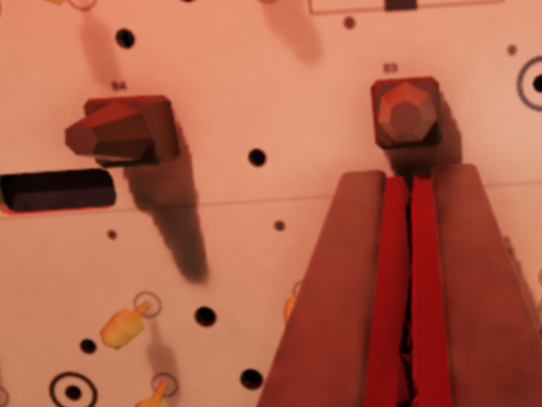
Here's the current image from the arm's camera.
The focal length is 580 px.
1. How far from the camera would you say pixel x=353, y=8 is, in centimeters? Leave out the unit.
7.4
2. Compared with pixel x=241, y=204, is pixel x=395, y=118 farther from the camera? (Y/N)
N
3. Does pixel x=57, y=127 or pixel x=283, y=340 sit farther from the camera?
pixel x=57, y=127
4. Work out how far pixel x=325, y=166 is from the camera's viewpoint. Answer in centimeters. Leave out the unit.
7.9
5. What depth would a depth sensor at the camera report for pixel x=170, y=346, in centimeters? Leave out the unit.
8.9
